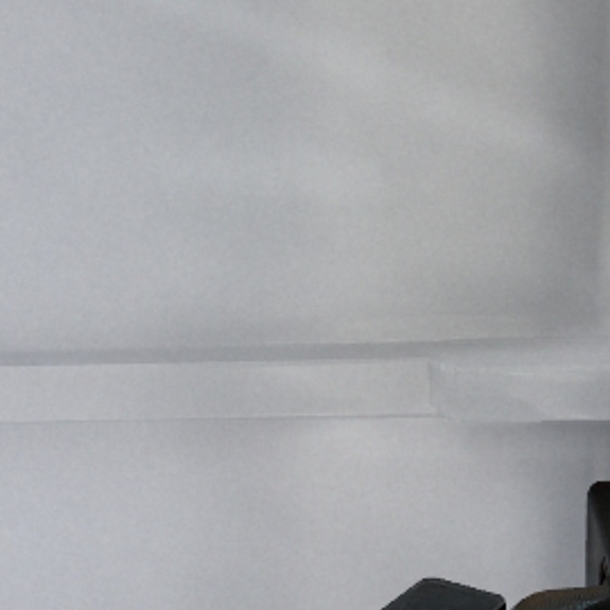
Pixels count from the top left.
The camera's distance to the point at (168, 55) comes out to 156 mm.
The point at (419, 236) has a depth from the camera of 158 mm.
The straight-line distance between the point at (118, 326) and the point at (421, 109) is 47 mm.
The point at (538, 240) sits 157 mm from the camera.
